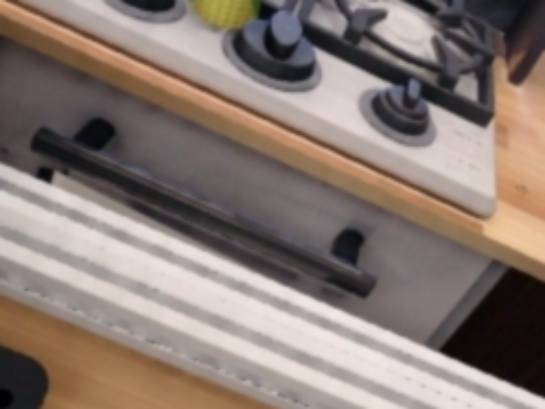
Does the stove knob at (399, 114) fall at a range of less than 0.2 m from the camera? Reply YES or NO. -> NO
Estimate depth: the surface at (68, 259). -> 0.262 m
Give the depth of the surface at (22, 138) relative to the camera. -> 0.460 m
i need the depth for the surface at (283, 51) -> 0.384 m
how far away is the surface at (515, 302) from the camera in this shot -> 0.965 m
Need depth of the surface at (108, 141) from the camera. -> 0.429 m
Report the depth value at the surface at (158, 149). -> 0.432 m
